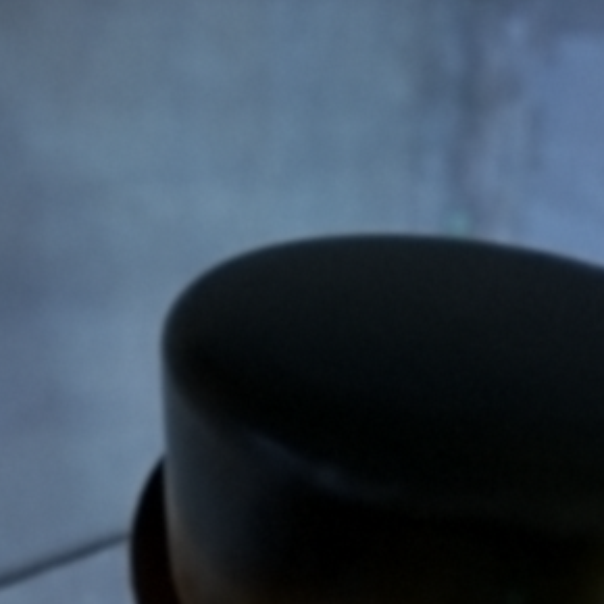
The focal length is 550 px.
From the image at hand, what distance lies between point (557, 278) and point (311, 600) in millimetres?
28

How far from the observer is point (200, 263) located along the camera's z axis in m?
0.176

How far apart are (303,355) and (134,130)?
0.457 feet

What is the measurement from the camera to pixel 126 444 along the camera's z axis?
0.186 meters

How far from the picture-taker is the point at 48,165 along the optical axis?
0.461ft

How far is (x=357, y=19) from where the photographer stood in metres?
0.174

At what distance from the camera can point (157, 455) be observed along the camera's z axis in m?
0.195

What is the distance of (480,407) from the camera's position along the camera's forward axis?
2.5 cm

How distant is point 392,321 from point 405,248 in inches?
0.55

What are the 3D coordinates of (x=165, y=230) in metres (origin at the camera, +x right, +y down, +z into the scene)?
(-0.043, -0.022, 0.165)

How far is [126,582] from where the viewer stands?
20.4cm

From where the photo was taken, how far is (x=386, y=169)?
0.665 ft

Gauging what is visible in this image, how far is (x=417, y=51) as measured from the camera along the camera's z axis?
191 mm

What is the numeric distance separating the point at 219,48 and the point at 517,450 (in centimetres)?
15.6

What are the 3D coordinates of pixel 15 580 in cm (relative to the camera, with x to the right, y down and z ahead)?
(-9.7, 9.3, 17.9)

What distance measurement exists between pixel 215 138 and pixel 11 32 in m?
0.061

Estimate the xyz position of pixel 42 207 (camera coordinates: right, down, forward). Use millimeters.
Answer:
(-72, -26, 143)
